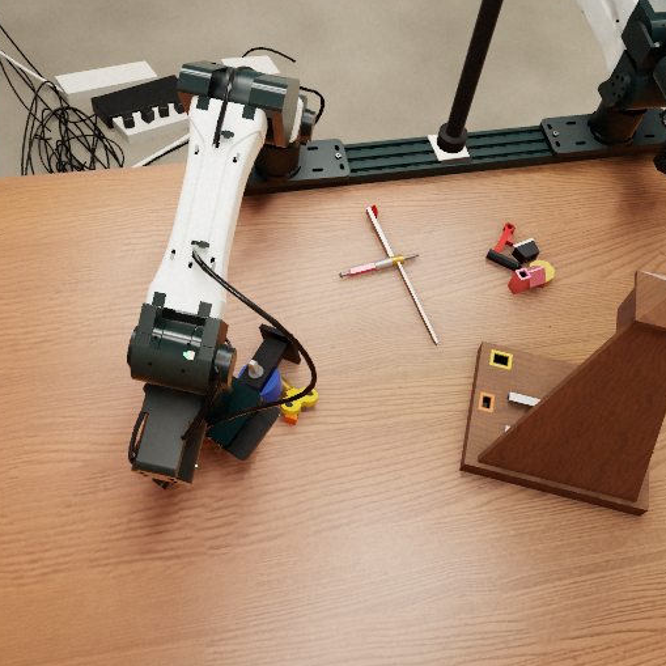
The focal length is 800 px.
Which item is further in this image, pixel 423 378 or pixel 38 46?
pixel 38 46

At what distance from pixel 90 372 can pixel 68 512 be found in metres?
0.173

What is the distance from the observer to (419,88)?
2325 millimetres

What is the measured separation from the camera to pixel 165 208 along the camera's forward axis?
108.7 cm

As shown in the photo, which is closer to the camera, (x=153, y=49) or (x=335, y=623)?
(x=335, y=623)

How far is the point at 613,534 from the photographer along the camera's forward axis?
3.022ft

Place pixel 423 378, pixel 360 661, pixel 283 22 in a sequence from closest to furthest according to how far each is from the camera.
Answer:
pixel 360 661, pixel 423 378, pixel 283 22

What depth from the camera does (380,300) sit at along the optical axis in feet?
3.441

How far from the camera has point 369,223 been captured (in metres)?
1.112

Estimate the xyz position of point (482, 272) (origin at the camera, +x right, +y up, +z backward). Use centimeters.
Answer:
(20.1, 8.1, -108.9)

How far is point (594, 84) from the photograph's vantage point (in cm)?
240.8

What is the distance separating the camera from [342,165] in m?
1.124

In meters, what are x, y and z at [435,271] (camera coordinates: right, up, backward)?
(0.136, 0.082, -1.082)

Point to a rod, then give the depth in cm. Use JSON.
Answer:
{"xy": [376, 266], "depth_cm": 106.0}

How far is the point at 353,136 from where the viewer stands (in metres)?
2.203

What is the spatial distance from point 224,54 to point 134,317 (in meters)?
1.537

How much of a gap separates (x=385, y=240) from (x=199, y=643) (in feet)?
1.837

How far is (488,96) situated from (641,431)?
170.6 centimetres
